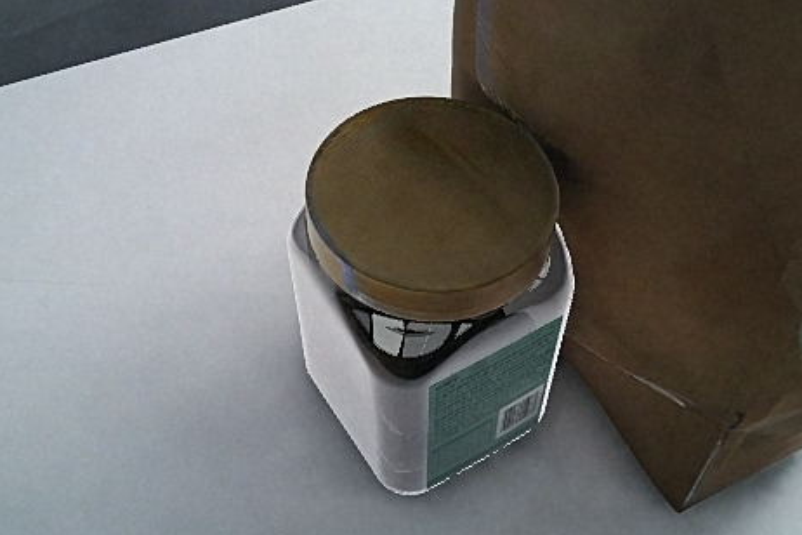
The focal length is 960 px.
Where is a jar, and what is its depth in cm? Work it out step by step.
Position in the image: (412, 443)
Opposite edges: (303, 345), (555, 365)
Size in the image = sqrt((555 - 303)**2 + (365 - 345)**2) = 253 px
True size ~ 11.0 cm
Distance = focal length * true size / size in the image = 960 * 11.0 / 253 = 41.7 cm
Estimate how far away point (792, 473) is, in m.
0.442
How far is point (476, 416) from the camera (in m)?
0.394
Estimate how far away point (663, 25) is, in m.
0.300
